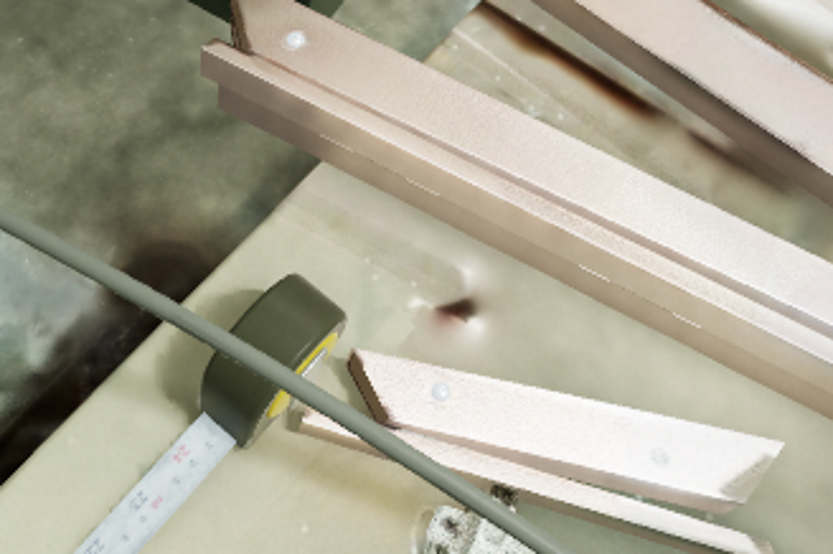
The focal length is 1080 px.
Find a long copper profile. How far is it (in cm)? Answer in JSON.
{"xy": [349, 100], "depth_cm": 50.8}
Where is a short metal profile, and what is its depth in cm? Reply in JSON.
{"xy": [435, 412], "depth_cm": 45.6}
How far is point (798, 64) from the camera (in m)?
0.558
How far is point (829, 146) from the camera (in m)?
0.539
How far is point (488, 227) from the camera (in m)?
0.510
